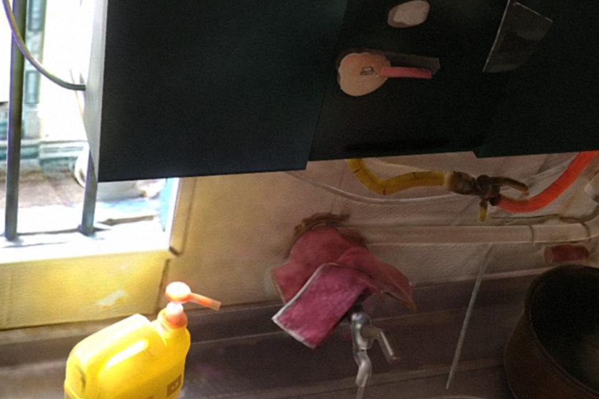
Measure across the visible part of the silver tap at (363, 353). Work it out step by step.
Physical span: about 9.1 cm
Edges: (356, 305), (368, 384)
Span in the image = sqrt((368 - 356)^2 + (384 - 305)^2) = 80 px
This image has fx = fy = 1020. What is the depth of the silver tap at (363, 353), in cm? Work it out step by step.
Distance = focal length * physical span / span in the image = 1020 * 9.1 / 80 = 116.0 cm
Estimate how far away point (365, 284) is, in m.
1.187
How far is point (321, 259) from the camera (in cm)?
123.6
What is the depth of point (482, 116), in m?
0.950
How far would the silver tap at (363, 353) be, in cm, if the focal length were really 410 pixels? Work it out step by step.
Distance = focal length * physical span / span in the image = 410 * 9.1 / 80 = 46.6 cm
